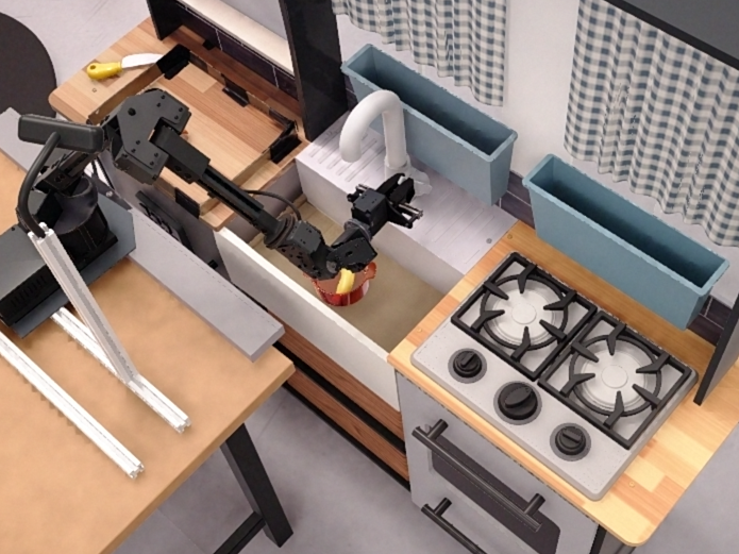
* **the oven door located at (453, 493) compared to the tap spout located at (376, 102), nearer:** the tap spout
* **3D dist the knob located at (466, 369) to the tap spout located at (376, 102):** 0.35 meters
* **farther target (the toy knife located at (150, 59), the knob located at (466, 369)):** the toy knife
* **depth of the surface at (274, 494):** 1.61 meters
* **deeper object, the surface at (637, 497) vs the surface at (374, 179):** the surface at (374, 179)
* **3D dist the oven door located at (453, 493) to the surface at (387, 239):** 0.39 meters
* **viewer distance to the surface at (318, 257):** 1.27 meters
